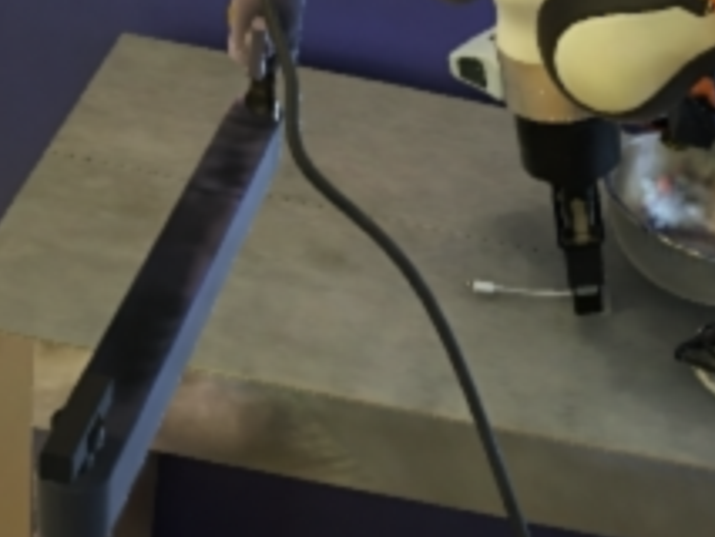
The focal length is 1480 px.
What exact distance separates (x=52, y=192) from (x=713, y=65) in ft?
1.804

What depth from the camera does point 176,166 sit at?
3.989 ft

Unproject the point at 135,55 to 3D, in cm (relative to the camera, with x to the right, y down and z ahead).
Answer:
(-19.6, -19.1, 135.1)

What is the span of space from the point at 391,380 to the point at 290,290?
0.117 meters

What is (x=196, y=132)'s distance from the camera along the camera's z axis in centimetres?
126.1

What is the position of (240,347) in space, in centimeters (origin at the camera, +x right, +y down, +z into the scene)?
(-8.0, 5.4, 104.4)

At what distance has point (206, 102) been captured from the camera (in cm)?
130.3

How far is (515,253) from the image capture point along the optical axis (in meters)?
1.183

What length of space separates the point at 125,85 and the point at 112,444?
90.3 cm

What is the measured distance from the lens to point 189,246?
0.522 metres

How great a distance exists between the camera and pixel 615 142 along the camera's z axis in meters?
1.034

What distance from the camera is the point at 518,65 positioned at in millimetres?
988

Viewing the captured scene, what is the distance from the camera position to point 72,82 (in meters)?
1.419

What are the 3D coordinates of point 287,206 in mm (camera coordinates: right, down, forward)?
(-55, -50, 1192)

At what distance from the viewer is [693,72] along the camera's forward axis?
0.834 meters
